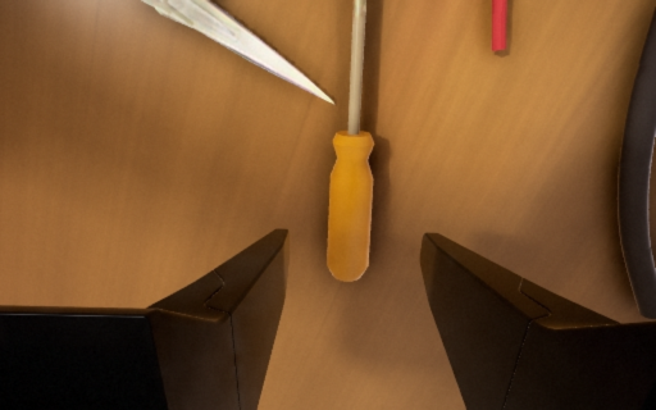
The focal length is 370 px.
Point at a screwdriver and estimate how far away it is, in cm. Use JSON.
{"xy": [345, 255], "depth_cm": 13.8}
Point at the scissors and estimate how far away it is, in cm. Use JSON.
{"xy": [245, 39], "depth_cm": 12.0}
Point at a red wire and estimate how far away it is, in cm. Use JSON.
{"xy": [496, 17], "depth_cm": 11.7}
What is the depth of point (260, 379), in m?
0.084
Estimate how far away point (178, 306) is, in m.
0.063
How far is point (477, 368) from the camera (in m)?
0.079
